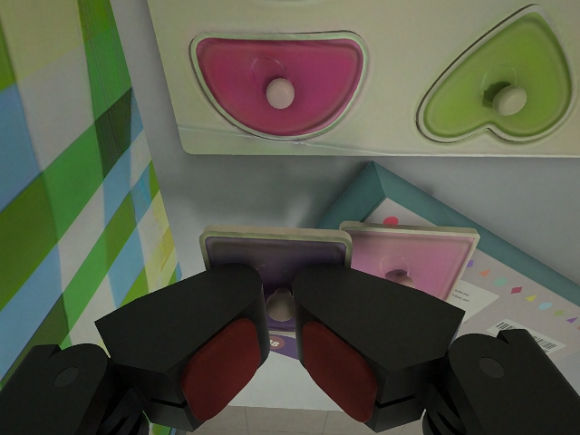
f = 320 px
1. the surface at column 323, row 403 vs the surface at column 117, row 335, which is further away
surface at column 323, row 403
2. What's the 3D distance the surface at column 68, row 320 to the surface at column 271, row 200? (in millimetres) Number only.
191
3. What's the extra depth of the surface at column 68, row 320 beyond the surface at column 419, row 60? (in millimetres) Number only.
108
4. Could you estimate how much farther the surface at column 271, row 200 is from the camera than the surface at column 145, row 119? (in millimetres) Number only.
32
